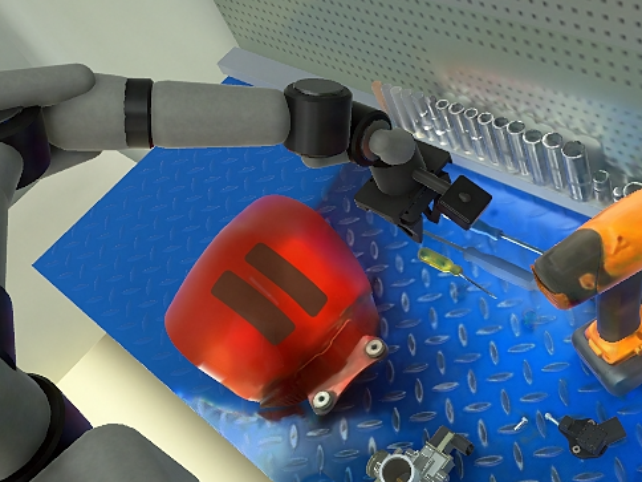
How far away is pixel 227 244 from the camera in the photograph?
0.894 m

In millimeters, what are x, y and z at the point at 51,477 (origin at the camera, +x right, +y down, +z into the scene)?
(-173, 151, 513)

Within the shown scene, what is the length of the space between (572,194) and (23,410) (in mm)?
665

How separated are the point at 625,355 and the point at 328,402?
0.310 metres

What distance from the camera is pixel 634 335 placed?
76.1cm

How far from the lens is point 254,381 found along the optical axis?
0.874m

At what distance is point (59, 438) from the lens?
1.805ft

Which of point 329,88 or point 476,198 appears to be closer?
point 329,88

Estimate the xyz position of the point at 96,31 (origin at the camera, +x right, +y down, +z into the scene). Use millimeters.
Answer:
(-572, -534, 2008)

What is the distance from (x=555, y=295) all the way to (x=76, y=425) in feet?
1.306

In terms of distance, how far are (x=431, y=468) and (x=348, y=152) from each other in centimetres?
32.7

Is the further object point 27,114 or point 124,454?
point 27,114

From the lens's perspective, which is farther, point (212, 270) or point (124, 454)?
point (212, 270)

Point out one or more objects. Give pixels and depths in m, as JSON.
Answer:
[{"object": "red motorcycle body panel", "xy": [303, 320], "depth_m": 0.848}, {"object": "blue screwdriver", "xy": [495, 231], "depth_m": 0.967}, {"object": "orange cordless drill", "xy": [637, 344], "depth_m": 0.766}, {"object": "socket", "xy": [520, 156], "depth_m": 0.954}]

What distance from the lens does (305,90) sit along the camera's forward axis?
2.310 feet

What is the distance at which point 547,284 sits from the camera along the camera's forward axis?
67.1 centimetres

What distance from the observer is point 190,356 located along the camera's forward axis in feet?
2.975

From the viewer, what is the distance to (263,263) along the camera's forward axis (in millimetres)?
860
